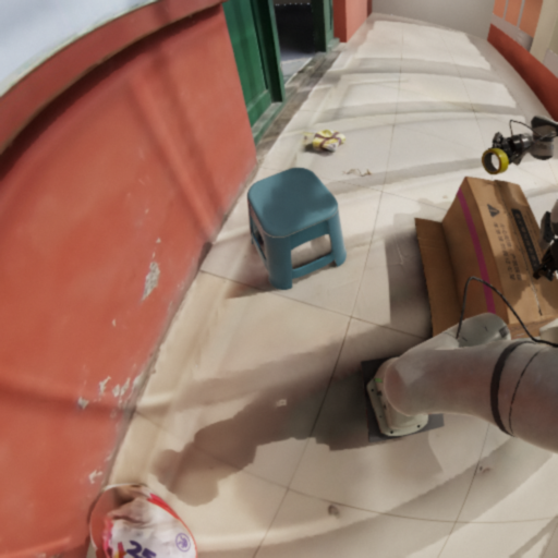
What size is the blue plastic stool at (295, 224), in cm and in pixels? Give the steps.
Real size ≈ 35.1 cm
Edges: (273, 175), (316, 270)
Size in pixels = sqrt((316 - 273)^2 + (270 - 175)^2) = 104 px
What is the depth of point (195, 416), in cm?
80.7
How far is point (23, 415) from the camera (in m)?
0.392
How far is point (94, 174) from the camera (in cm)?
48.9
